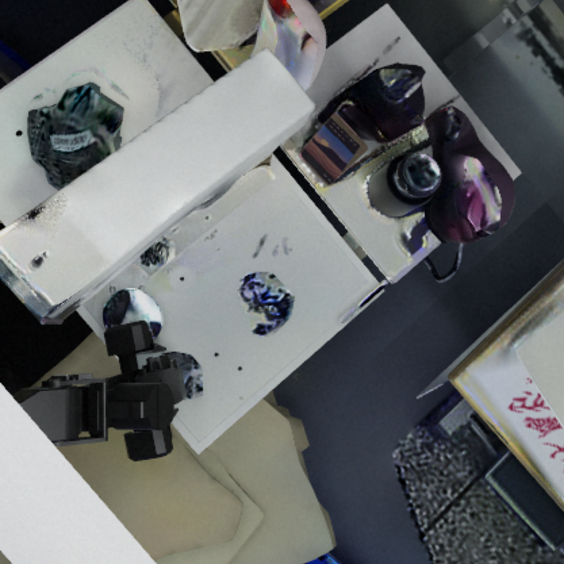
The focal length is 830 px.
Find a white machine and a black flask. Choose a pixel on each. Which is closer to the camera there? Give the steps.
White machine: pixel (245, 114), depth: about 95.3 cm
Black flask: pixel (399, 204), depth: about 125.2 cm
Depths: 95.3 < 125.2
Closer to the camera: white machine
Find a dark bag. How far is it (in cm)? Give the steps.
Pixel: (387, 87)
Opposite edges: (361, 78), (396, 137)
Size in pixels = sqrt((396 - 361)^2 + (137 - 78)^2) = 69 px
Physical size: about 10.0 cm
Distance = focal length * physical size / size in pixels = 830 * 10.0 / 69 = 120.3 cm
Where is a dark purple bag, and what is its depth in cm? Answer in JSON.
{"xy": [467, 185], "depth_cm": 123.3}
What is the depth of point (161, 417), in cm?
101.6
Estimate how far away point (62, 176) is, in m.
1.227
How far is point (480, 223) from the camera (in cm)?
122.7
